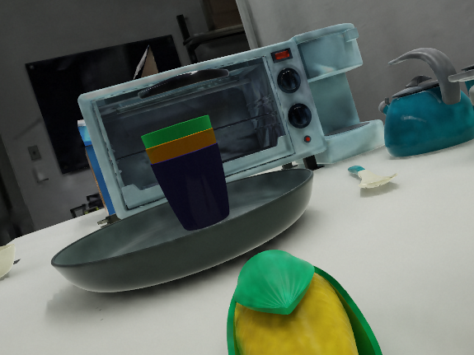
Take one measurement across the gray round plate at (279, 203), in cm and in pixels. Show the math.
True size ~ 20.2 cm
Edges: (63, 276), (311, 194)
Apparent size = sqrt((311 - 63)**2 + (276 - 194)**2) = 261 px
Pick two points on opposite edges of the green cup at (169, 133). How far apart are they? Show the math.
True size ~ 7.4 cm
Edges: (143, 142), (210, 120)
Apparent size = sqrt((210 - 143)**2 + (142 - 120)**2) = 71 px
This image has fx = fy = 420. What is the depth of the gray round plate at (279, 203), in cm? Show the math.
Distance = focal length * true size / apparent size = 420 * 20.2 / 261 = 32.5 cm
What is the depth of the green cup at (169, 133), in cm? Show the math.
Distance = focal length * true size / apparent size = 420 * 7.4 / 71 = 43.8 cm
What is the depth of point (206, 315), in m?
0.238
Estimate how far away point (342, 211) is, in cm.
37.0
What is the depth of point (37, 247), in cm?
80.3
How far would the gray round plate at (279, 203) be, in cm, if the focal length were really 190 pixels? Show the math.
Distance = focal length * true size / apparent size = 190 * 20.2 / 261 = 14.7 cm
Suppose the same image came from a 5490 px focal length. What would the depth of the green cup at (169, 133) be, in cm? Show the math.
Distance = focal length * true size / apparent size = 5490 * 7.4 / 71 = 572.2 cm
